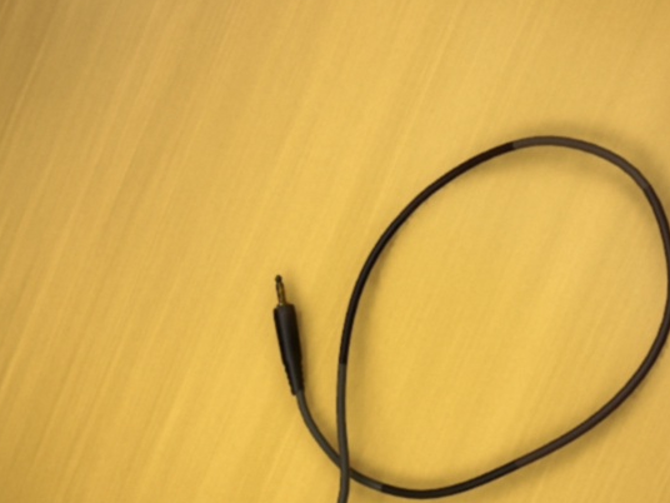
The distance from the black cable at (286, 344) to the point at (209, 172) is 10.6 centimeters.
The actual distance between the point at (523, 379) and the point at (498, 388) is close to 1.2 centimeters.
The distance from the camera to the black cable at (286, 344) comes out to 68.9 centimeters.
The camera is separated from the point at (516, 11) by 65.5 centimeters.
